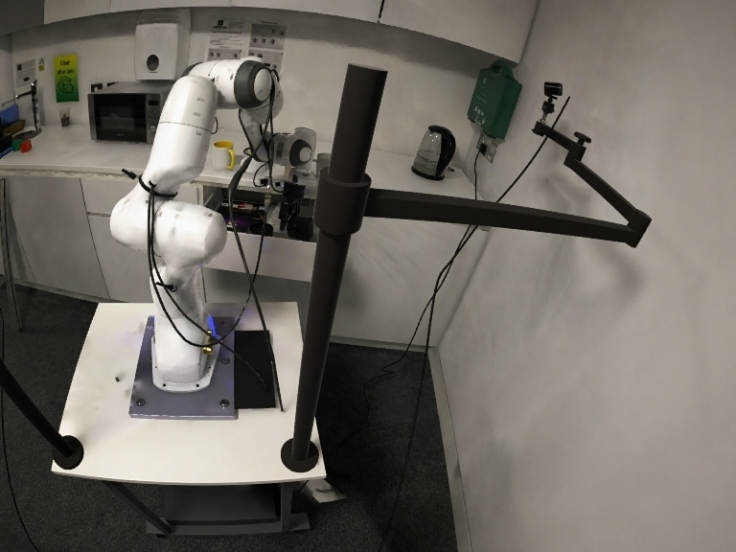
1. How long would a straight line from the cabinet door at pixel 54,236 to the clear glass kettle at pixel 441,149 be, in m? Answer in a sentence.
That's roughly 1.97 m.
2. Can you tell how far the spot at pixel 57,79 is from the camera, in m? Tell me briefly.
Depth: 1.36 m.
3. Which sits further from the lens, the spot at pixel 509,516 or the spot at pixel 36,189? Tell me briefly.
The spot at pixel 36,189.
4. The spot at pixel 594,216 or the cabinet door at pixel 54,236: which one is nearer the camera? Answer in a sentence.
The spot at pixel 594,216 is nearer.
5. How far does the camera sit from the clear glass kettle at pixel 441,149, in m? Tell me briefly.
1.54 m from the camera.
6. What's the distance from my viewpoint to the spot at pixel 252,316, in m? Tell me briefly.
Roughly 0.96 m from the viewpoint.
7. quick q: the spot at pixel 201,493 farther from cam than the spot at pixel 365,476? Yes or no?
No
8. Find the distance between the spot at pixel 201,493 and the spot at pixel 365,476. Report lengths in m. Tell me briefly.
Approximately 0.67 m.
